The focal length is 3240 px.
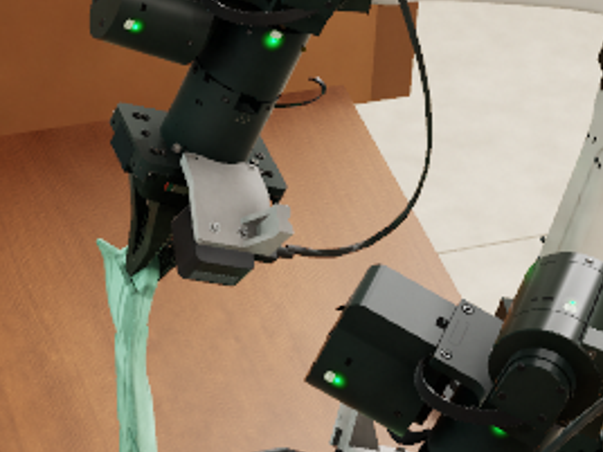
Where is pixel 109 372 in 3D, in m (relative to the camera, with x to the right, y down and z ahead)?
(-0.141, 0.107, 2.370)

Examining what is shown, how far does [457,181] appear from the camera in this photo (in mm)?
3838

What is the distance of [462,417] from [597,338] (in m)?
0.079

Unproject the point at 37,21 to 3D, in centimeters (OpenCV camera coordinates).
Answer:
(-20.7, -16.0, 253.6)

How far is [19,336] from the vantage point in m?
2.399

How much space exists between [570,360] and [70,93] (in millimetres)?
1074

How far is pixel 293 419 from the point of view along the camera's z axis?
2336 mm

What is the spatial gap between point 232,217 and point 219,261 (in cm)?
3.1

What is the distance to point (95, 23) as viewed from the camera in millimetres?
1930

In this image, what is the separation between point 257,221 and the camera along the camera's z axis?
1.940m

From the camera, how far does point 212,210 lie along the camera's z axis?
1934 mm

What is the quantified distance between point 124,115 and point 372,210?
1.905 ft

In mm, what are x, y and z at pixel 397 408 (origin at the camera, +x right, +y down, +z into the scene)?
(48, 92, 1641)

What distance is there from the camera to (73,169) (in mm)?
2566

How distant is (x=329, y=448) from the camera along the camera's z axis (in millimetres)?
2313

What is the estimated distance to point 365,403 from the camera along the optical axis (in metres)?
1.647
